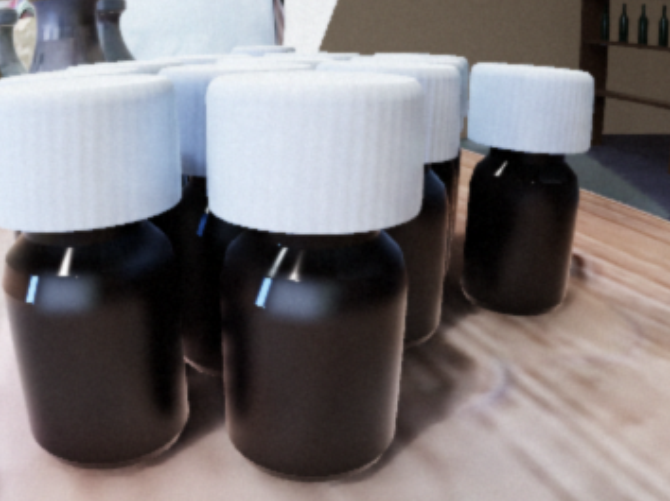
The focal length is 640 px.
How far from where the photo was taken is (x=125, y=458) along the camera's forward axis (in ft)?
0.27

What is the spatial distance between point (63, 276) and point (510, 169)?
0.299 ft

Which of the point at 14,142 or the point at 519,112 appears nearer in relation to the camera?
the point at 14,142

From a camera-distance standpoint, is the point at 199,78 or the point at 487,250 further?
the point at 487,250

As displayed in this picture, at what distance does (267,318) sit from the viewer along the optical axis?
75 mm

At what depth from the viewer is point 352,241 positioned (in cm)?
7.6

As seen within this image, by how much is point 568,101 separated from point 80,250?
0.09m

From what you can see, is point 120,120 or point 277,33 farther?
point 277,33

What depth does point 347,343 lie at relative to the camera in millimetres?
76

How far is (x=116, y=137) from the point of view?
6.8 centimetres

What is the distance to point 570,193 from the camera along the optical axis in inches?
5.04

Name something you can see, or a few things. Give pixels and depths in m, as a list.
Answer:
- capped small dark bottle (129, 312): 0.076 m

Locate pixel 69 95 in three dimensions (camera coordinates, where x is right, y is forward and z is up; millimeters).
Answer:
(-29, 64, 17)

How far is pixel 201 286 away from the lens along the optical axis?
0.336 ft

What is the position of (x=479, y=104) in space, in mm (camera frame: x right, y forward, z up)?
(30, 127, 30)

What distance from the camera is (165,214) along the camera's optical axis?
5.11 inches

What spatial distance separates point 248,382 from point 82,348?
0.02 metres
